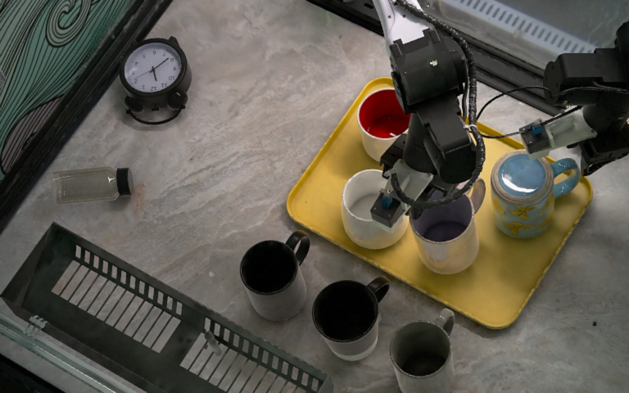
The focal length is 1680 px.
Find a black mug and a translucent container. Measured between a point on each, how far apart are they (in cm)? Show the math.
Black mug: pixel (278, 296), depth ≈ 226.8 cm
Translucent container: pixel (73, 187), depth ≈ 242.8 cm
Difference in the image plane ≈ 33.5 cm
Depth difference = 242.8 - 226.8 = 16.0 cm
Straight-line distance = √(difference in the image plane² + depth difference²) = √(33.5² + 16.0²) = 37.1 cm
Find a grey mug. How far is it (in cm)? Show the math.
Location: (426, 363)
Edge pixels: (389, 350), (451, 350)
Apparent size = 451 - 389 = 62 px
True size ≈ 8.1 cm
Depth = focal length · true size / apparent size = 1680 · 8.1 / 62 = 219.5 cm
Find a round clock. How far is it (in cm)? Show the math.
Location: (155, 72)
Edge pixels: (151, 38), (161, 124)
Apparent size = √((161 - 151)² + (124 - 38)²) = 87 px
True size ≈ 13.4 cm
Depth = focal length · true size / apparent size = 1680 · 13.4 / 87 = 258.8 cm
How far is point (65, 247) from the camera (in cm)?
206.2
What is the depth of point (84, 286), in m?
2.407
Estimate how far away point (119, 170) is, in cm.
243.5
